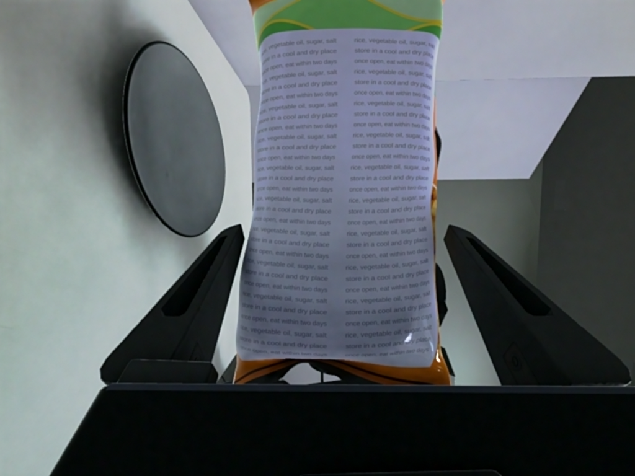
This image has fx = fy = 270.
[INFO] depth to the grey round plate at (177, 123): 34.7cm
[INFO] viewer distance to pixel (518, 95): 93.3cm
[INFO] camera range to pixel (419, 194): 11.5cm
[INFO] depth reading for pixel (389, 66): 11.9cm
